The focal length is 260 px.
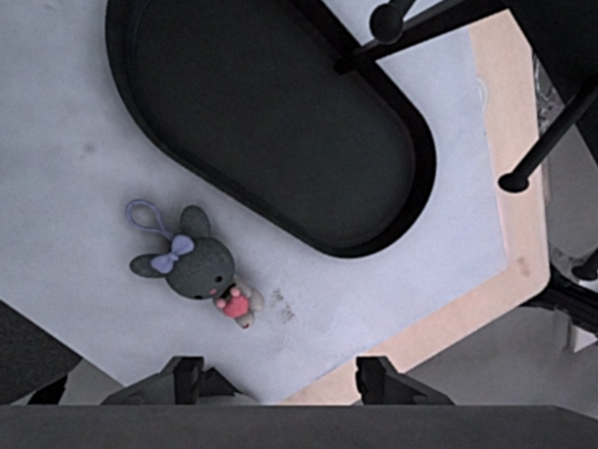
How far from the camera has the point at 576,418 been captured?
0.075m

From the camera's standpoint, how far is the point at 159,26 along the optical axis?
0.205 meters

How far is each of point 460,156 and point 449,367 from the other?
159.7 cm

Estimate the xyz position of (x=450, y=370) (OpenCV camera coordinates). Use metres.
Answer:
(0.856, 0.855, 1.453)

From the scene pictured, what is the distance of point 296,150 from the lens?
10.02 inches

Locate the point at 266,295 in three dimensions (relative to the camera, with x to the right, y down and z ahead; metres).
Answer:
(-0.040, 0.088, 0.295)

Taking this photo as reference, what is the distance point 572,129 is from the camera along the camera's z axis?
1.156 metres

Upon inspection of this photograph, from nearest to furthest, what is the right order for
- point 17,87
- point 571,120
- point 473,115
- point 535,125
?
point 571,120 → point 17,87 → point 473,115 → point 535,125

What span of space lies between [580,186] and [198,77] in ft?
5.557

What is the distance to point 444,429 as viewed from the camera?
0.069 m

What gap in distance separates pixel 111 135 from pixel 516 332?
201.0 centimetres

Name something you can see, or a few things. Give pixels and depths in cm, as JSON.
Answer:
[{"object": "black holder", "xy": [245, 55], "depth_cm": 22.4}]

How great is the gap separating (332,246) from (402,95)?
6.07 inches

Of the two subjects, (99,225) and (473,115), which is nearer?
(99,225)

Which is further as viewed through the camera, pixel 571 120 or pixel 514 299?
pixel 514 299

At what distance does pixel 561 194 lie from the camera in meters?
1.251

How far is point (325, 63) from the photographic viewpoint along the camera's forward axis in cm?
24.1

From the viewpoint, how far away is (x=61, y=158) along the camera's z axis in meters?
0.210
